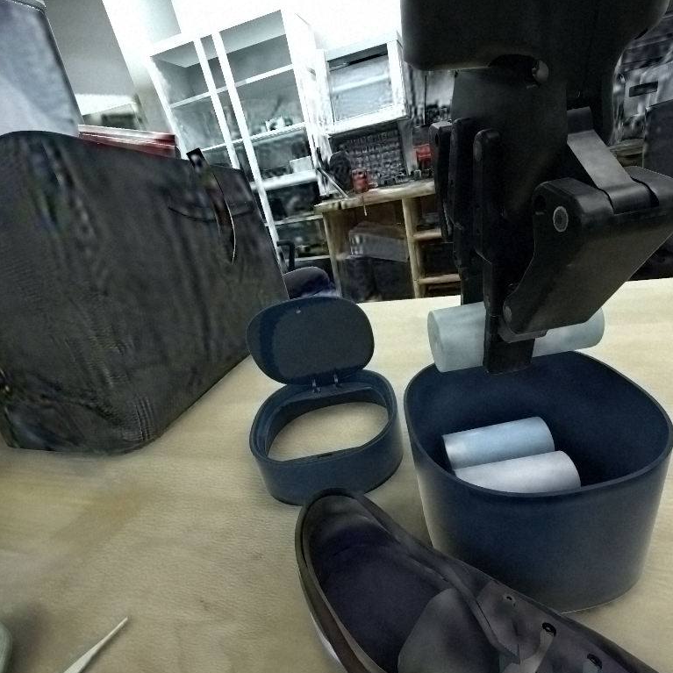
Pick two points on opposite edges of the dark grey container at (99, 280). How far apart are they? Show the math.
True span ≈ 30.3 cm
Opposite edges: (45, 130), (155, 436)
Span in the image = √((155 - 45)² + (436 - 130)²) = 325 px
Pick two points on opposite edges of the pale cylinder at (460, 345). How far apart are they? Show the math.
True span ≈ 3.2 cm
Opposite edges: (454, 306), (464, 368)
Span in the image = √((464 - 454)² + (368 - 306)²) = 63 px
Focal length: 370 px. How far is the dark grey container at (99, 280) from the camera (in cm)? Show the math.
Depth = focal length · true span / span in the image = 370 · 30.3 / 325 = 34.5 cm
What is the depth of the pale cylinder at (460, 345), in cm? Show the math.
Depth = focal length · true span / span in the image = 370 · 3.2 / 63 = 18.8 cm
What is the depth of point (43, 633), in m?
0.243
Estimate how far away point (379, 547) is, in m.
0.226
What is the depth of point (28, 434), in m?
0.440
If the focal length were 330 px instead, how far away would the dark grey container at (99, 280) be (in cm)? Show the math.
Depth = focal length · true span / span in the image = 330 · 30.3 / 325 = 30.8 cm
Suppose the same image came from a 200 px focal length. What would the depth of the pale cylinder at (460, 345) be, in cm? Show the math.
Depth = focal length · true span / span in the image = 200 · 3.2 / 63 = 10.2 cm
